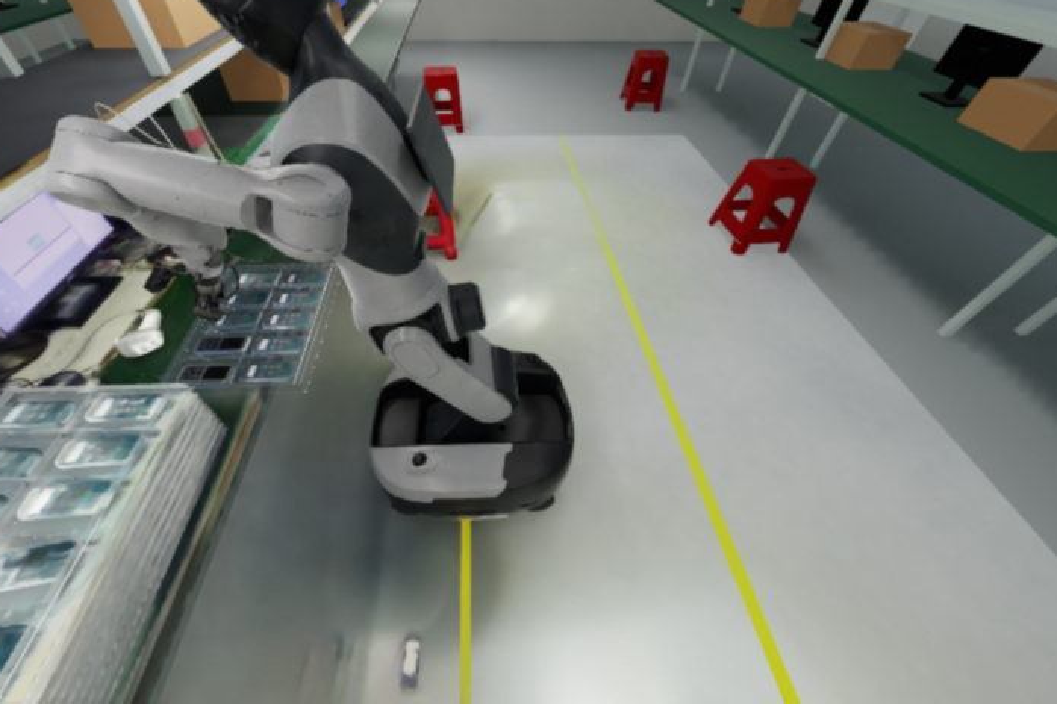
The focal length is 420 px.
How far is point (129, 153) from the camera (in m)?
0.562
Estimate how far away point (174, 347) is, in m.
1.081
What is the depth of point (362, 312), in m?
1.021
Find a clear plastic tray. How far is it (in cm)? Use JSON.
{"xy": [14, 606], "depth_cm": 55.8}
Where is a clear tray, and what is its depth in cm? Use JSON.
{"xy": [314, 341], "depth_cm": 106.9}
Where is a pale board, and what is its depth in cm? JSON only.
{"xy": [132, 283], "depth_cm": 122.9}
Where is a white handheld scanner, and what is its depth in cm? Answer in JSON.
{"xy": [140, 344], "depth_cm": 103.8}
